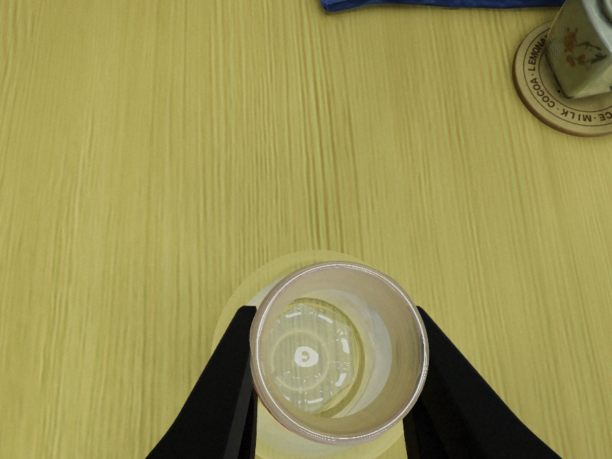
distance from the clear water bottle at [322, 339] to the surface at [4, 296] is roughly 20.6 cm
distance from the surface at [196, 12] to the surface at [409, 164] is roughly 19.9 cm
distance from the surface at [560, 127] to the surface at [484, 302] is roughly 13.5 cm
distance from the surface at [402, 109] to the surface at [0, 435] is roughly 33.1 cm
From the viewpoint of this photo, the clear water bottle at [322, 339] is 28.0 cm away.
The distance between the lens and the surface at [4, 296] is 31.1 cm.
